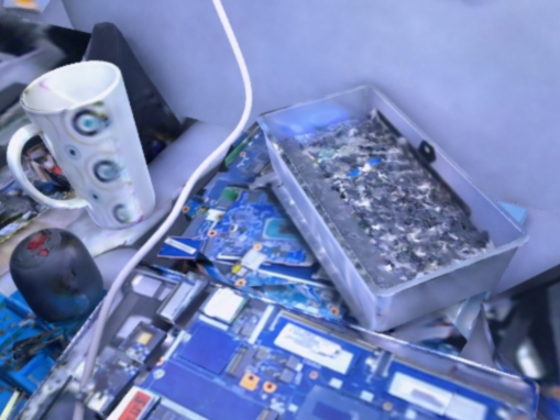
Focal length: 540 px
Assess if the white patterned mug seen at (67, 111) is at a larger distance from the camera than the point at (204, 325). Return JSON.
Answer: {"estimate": true}
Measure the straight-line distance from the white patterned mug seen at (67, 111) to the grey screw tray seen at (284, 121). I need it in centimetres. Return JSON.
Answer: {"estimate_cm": 18.5}
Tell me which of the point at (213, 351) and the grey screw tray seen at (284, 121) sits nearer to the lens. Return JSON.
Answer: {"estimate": "point at (213, 351)"}
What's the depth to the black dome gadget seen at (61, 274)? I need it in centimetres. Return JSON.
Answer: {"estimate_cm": 43.8}
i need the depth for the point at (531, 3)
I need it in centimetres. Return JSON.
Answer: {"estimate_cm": 38.8}
